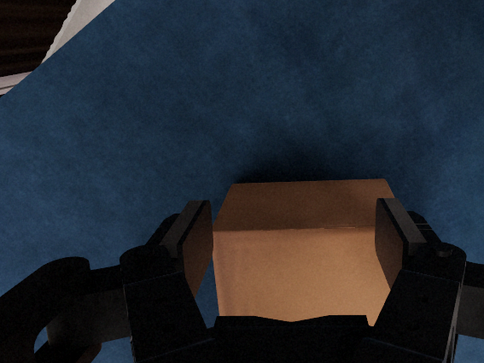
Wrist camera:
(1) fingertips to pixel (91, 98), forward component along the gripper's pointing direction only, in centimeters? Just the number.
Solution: 8.8
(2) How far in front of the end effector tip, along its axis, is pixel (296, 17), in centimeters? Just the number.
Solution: 8.4
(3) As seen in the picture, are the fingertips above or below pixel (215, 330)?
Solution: above
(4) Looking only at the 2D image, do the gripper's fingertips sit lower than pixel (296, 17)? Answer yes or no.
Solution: yes
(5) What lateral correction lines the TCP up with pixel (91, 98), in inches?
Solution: left 4.4
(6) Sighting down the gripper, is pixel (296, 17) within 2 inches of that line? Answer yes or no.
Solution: no
